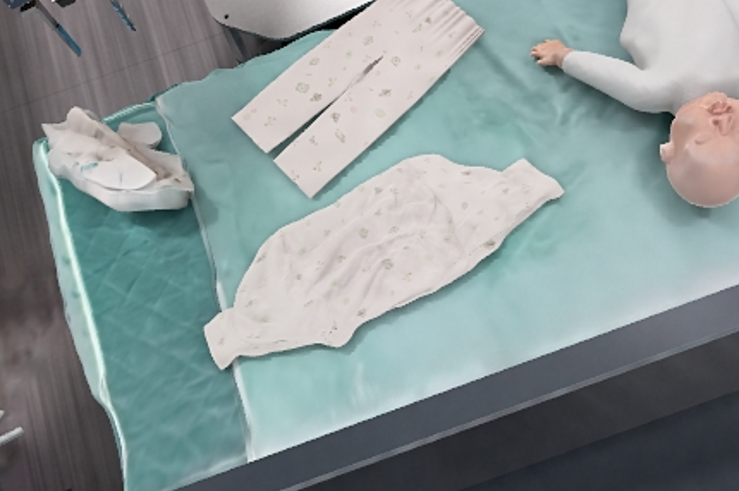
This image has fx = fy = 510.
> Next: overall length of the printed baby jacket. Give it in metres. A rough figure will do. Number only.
0.54
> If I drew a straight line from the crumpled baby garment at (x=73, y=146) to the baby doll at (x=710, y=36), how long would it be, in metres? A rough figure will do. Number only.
0.90
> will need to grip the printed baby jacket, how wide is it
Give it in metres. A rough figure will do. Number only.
0.19
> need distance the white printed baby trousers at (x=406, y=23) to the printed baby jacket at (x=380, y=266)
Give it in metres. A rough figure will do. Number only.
0.40
